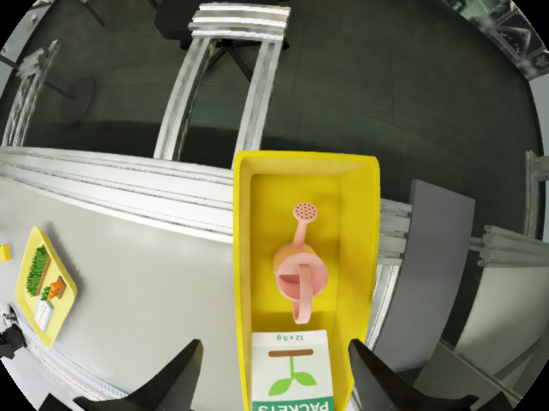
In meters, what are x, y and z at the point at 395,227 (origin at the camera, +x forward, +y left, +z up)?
(0.266, -0.168, -0.030)

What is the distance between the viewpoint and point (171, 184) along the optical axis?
0.831 ft

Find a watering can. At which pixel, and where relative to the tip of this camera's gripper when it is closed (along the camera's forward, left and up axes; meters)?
[304, 265], offset (0.090, -0.027, 0.026)

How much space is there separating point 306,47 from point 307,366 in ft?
4.563

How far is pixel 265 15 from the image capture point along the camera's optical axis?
22.5cm

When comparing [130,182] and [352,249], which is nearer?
[352,249]

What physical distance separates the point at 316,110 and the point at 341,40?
58.1cm

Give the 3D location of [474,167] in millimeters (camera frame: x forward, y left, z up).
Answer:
(1095, -1474, 281)

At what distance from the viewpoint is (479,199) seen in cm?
110.0

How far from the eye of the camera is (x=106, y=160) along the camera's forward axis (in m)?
0.256

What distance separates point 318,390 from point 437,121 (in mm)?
1563

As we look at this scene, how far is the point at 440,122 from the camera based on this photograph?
107.4 cm

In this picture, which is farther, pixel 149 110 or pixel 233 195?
pixel 149 110

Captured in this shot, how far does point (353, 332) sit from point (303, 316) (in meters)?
0.067

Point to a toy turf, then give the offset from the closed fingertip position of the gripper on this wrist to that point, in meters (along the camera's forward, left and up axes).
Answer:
(39,258), offset (0.102, 0.407, -0.009)

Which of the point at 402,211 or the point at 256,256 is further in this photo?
the point at 402,211

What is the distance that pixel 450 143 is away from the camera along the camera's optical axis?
1079mm

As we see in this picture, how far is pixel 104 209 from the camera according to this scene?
249 millimetres

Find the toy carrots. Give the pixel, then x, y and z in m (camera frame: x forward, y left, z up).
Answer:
(58, 292), at (0.227, 0.387, -0.156)

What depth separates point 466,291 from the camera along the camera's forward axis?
1.103 meters
